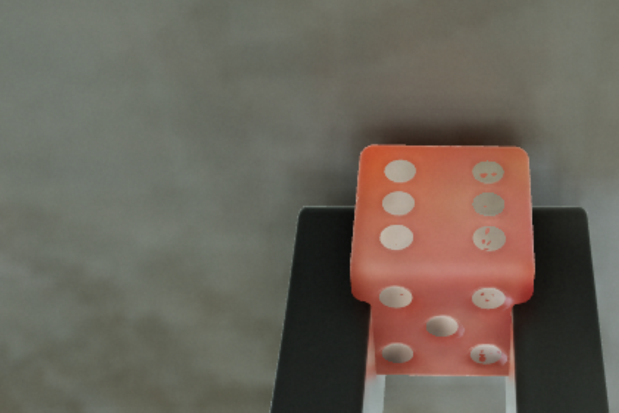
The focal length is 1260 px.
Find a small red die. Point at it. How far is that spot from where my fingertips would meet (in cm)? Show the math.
Where the fingertips would meet: at (444, 271), depth ≈ 12.0 cm
Small red die: at (455, 310), depth ≈ 10.4 cm
Ahead = object depth − fingertip depth = 10.4 − 12.0 = -1.6 cm
Right of the fingertips ≈ 0.1 cm
Down from the fingertips ≈ 0.1 cm
Distance = √(ahead² + right² + down²) = √((-1.6)² + 0.1² + 0.1²) = 1.6 cm
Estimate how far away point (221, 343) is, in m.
0.155
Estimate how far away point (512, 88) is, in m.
0.115
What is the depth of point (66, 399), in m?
0.168
